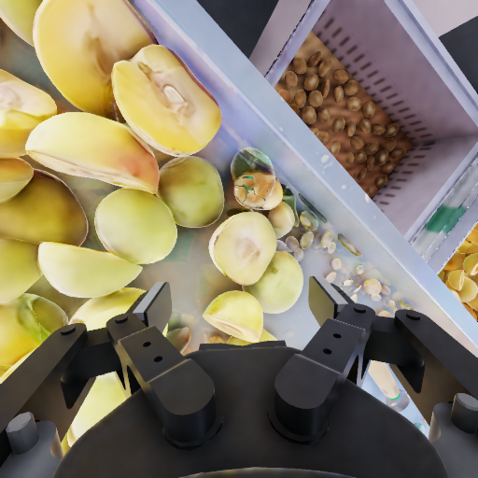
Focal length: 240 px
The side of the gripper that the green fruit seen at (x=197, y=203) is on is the left.
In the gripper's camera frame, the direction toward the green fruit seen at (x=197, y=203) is up.
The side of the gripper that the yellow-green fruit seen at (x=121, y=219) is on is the left.
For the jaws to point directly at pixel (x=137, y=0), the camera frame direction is up.
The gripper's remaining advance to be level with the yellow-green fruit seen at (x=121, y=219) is 1.5 cm.
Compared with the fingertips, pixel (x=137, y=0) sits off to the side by 5.3 cm to the left.
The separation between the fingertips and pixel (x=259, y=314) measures 4.4 cm.
